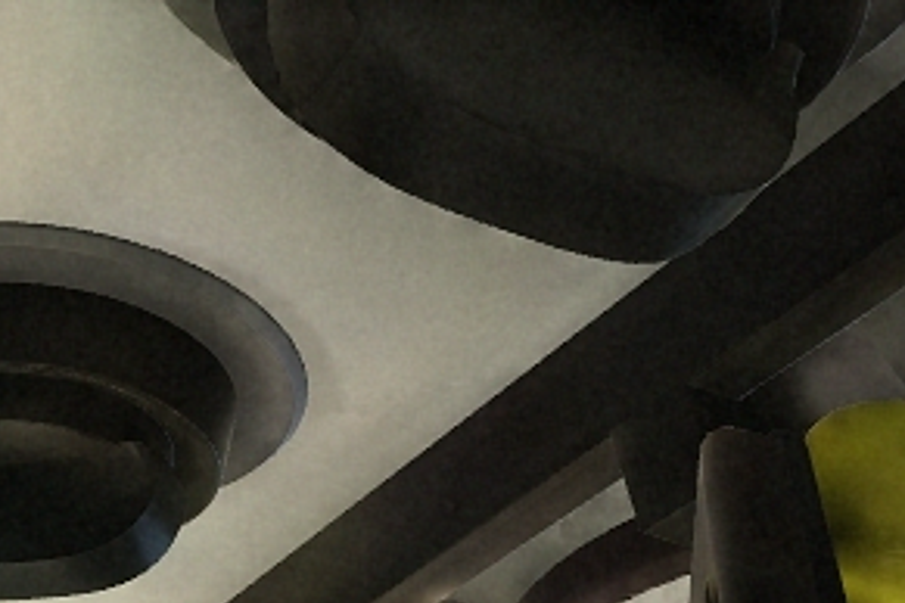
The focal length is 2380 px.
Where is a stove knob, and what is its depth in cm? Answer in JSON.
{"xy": [10, 436], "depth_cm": 20.5}
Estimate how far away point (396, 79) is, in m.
0.140
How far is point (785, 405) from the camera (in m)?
0.200
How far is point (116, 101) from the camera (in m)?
0.183
